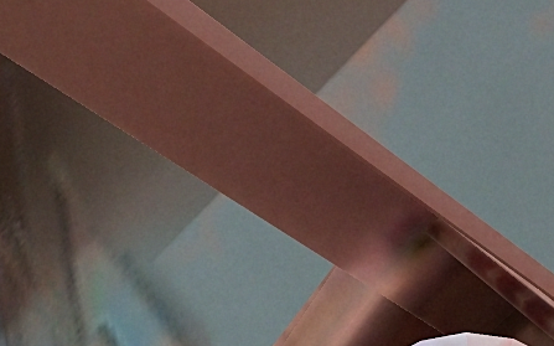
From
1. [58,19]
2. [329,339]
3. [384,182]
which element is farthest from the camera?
[329,339]

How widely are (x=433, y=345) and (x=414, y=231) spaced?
5.63 inches

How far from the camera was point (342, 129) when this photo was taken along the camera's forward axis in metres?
0.297

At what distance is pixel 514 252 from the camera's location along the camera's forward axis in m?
0.341

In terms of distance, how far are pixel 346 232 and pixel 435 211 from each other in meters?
0.024

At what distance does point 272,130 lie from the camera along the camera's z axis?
0.906 feet

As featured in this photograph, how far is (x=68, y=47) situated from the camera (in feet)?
0.827

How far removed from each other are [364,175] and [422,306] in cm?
4.8

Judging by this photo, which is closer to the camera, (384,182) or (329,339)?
(384,182)

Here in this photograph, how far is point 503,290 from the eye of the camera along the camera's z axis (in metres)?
0.277

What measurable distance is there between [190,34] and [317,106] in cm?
4.8

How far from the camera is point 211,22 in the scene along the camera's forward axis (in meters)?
0.280

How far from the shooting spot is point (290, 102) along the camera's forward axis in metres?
0.278

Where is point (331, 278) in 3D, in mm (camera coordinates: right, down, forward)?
(14, 27, 322)

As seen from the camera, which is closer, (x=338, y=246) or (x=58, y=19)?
(x=58, y=19)

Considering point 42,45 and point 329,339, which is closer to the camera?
point 42,45

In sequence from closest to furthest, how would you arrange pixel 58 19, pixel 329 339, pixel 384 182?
pixel 58 19, pixel 384 182, pixel 329 339

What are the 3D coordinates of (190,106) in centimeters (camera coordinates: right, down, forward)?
(-1.8, -1.4, 26.7)

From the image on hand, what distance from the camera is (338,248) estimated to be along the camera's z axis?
0.987 feet

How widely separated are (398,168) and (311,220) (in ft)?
0.101

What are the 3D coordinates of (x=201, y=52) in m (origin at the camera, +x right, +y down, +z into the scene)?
(-0.016, -0.025, 0.261)

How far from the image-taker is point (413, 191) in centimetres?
30.3
